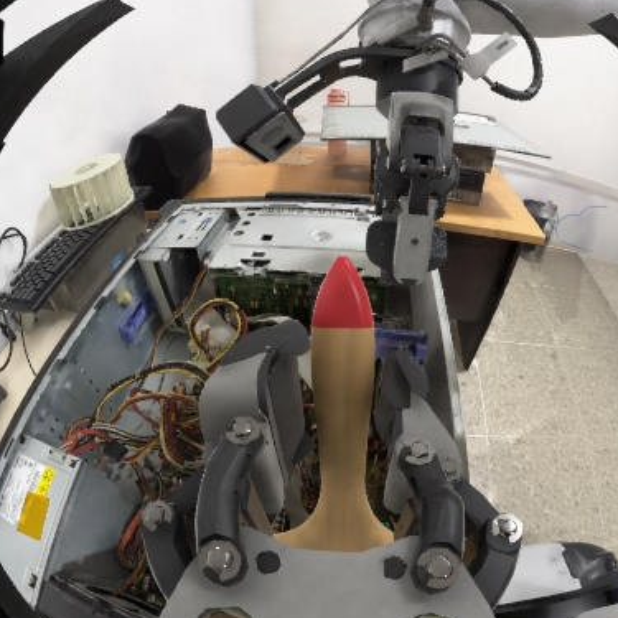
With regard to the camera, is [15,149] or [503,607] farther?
[15,149]

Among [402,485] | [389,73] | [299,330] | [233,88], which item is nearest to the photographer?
[402,485]

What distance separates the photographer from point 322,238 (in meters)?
0.467

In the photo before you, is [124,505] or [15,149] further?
[15,149]

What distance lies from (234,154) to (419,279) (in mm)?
1307

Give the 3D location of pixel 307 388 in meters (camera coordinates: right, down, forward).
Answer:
(-0.003, 0.105, 0.444)

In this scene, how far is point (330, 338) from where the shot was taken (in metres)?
0.120

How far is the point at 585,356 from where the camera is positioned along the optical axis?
1.346 m

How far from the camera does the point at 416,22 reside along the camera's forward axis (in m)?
0.143

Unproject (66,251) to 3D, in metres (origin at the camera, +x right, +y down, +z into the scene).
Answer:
(-0.483, -0.118, 0.556)

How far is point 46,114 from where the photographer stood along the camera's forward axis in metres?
0.572

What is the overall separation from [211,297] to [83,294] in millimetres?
353

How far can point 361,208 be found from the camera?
511 millimetres

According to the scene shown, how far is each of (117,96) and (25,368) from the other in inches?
31.81

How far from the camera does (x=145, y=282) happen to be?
19.61 inches

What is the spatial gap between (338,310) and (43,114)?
0.932 m

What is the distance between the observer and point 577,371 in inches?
50.70
